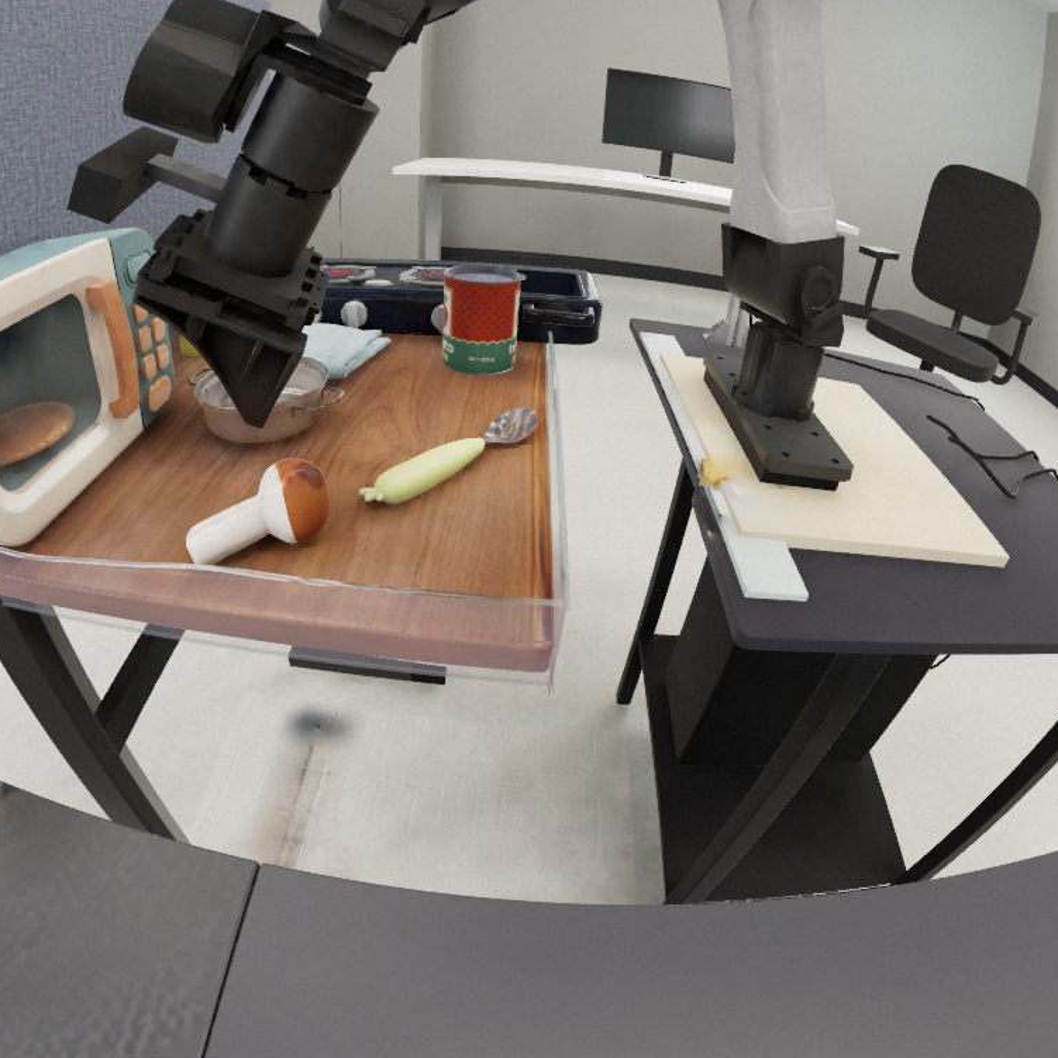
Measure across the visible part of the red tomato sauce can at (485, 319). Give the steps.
Actual size: about 6.3 cm
Endpoints: (443, 319), (518, 320)
Apparent size = sqrt((518 - 443)^2 + (320 - 319)^2) = 75 px
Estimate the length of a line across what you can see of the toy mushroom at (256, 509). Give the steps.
Actual size: about 7.2 cm
Endpoints: (195, 525), (329, 491)
Apparent size = sqrt((329 - 195)^2 + (525 - 491)^2) = 138 px
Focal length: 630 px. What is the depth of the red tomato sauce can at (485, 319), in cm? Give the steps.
Distance from the camera = focal length * actual size / apparent size = 630 * 6.3 / 75 = 52.9 cm
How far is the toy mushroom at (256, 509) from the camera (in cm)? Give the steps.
Distance from the camera = focal length * actual size / apparent size = 630 * 7.2 / 138 = 32.9 cm
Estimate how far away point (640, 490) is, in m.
1.665
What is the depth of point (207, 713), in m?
1.026
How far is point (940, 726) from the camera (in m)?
1.004
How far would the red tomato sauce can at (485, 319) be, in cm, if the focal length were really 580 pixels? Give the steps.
Distance from the camera = focal length * actual size / apparent size = 580 * 6.3 / 75 = 48.7 cm
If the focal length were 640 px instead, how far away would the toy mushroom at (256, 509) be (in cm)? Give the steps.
Distance from the camera = focal length * actual size / apparent size = 640 * 7.2 / 138 = 33.4 cm
